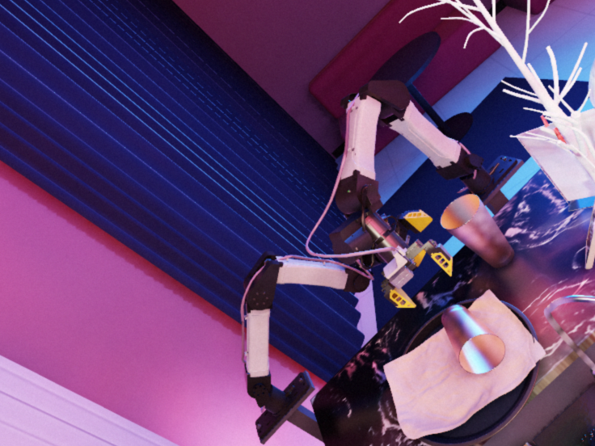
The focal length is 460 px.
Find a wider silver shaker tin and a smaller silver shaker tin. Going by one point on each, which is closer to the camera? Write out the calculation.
Wider silver shaker tin: at (469, 227), depth ≈ 93.7 cm
Smaller silver shaker tin: at (467, 337), depth ≈ 84.8 cm
Compare the depths: 84.8 < 93.7
Closer: smaller silver shaker tin
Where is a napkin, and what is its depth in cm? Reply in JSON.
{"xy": [416, 393], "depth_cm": 96.6}
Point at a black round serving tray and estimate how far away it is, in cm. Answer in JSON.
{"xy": [505, 411], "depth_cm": 80.5}
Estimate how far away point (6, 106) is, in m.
1.819
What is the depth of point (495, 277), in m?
1.018
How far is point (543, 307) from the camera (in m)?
0.882
